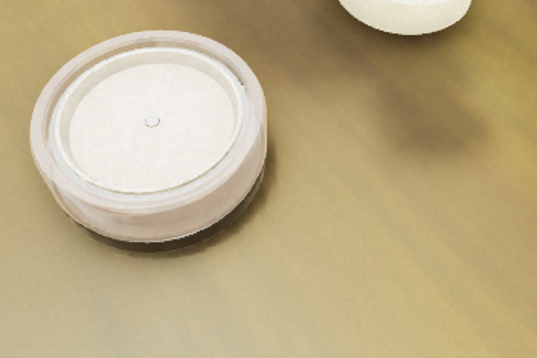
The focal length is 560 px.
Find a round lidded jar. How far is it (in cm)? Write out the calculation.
Location: (174, 163)
Edges: (28, 141), (266, 141)
Size in pixels = 266 - 28 = 238 px
Actual size: about 5.7 cm
Distance = focal length * actual size / size in pixels = 560 * 5.7 / 238 = 13.4 cm
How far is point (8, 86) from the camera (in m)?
0.176
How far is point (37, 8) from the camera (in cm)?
19.8
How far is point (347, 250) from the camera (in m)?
0.144
